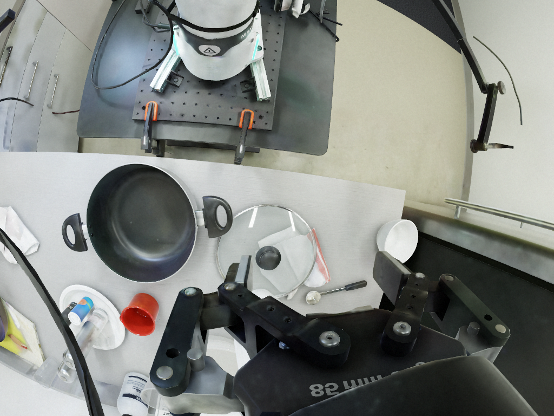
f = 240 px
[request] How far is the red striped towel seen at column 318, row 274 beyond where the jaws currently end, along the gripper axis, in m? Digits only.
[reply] 0.377
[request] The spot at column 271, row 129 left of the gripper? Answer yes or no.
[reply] yes
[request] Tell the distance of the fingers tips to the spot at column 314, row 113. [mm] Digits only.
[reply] 432
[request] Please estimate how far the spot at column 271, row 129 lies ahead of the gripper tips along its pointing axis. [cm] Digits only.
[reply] 35.9
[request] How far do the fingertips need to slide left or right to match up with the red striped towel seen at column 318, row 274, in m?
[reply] 0.090 right
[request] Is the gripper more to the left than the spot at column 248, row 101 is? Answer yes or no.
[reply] no
